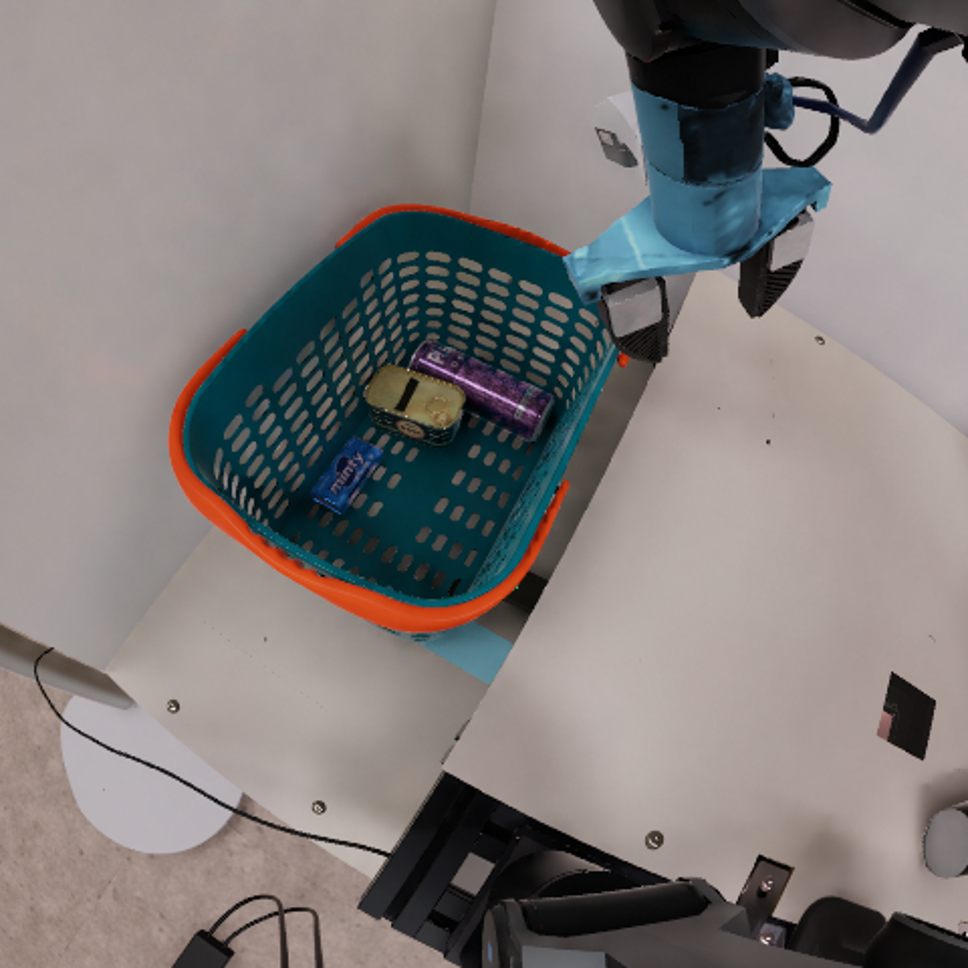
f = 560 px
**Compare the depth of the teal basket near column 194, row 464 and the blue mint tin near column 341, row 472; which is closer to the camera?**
The teal basket.

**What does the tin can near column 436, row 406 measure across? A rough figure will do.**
7 centimeters.

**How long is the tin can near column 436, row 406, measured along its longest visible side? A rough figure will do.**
10 centimeters.

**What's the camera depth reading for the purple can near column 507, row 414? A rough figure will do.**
58 centimeters.

